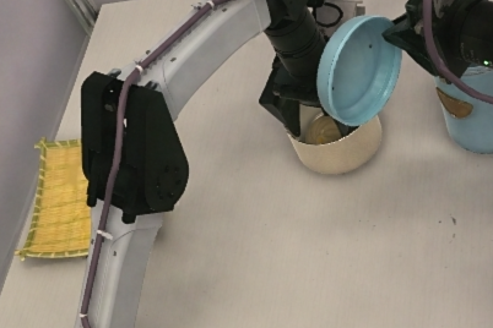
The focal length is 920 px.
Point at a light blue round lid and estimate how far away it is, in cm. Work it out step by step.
Location: (363, 80)
Edge pixels: (338, 120), (380, 16)
Apparent size = √((380 - 338)² + (120 - 16)²) = 112 px
True size ≈ 11.1 cm
Depth = focal length · true size / apparent size = 920 · 11.1 / 112 = 91.2 cm
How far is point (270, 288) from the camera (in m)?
1.117
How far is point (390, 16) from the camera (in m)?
1.316
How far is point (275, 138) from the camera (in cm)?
126.1
